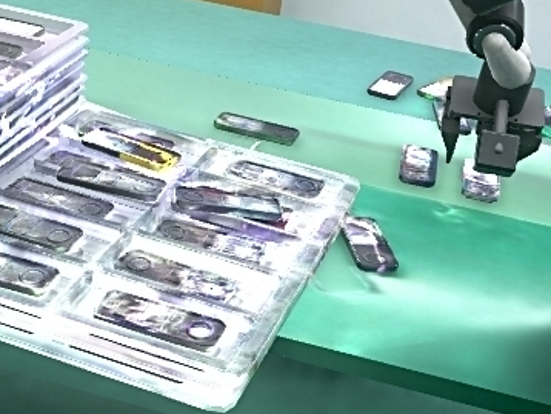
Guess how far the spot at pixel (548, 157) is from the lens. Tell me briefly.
It's about 1.48 metres away.
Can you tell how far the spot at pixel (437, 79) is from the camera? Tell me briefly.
The depth is 1.72 metres.
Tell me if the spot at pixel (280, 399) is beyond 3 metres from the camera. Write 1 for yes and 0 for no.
0
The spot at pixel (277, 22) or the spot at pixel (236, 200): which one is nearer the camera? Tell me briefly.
It's the spot at pixel (236, 200).
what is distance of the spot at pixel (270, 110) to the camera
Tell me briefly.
I'd say 1.49 metres.
